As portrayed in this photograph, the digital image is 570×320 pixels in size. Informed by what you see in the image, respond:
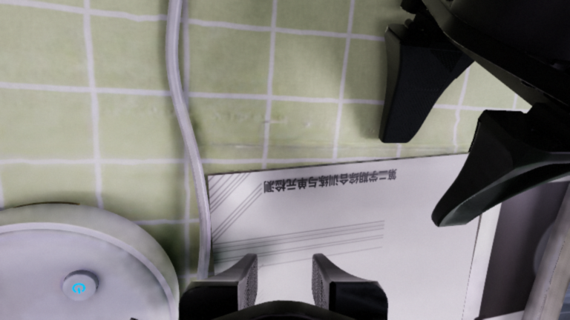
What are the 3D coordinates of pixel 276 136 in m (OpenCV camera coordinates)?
(-0.005, -0.015, 0.212)

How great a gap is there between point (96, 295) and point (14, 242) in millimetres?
46

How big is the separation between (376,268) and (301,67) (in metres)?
0.159

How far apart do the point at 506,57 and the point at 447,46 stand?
6.4 cm

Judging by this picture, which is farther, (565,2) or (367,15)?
(367,15)

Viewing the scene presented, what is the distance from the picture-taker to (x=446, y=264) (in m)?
0.275

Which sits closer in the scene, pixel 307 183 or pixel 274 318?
pixel 274 318

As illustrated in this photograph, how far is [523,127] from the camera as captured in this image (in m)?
0.124

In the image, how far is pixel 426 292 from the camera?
27.7 centimetres

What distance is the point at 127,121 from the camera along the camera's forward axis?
0.186 meters

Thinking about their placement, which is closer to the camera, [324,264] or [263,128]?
[324,264]

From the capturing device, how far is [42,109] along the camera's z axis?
0.571 feet

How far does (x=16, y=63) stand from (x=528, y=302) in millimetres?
430

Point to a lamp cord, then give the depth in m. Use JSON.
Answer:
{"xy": [172, 19], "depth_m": 0.173}

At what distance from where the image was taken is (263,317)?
11.6 cm

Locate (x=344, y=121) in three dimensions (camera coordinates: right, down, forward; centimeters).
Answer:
(3.9, -2.6, 22.2)

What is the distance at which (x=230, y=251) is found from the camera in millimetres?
219

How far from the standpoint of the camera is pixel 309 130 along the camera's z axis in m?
0.217
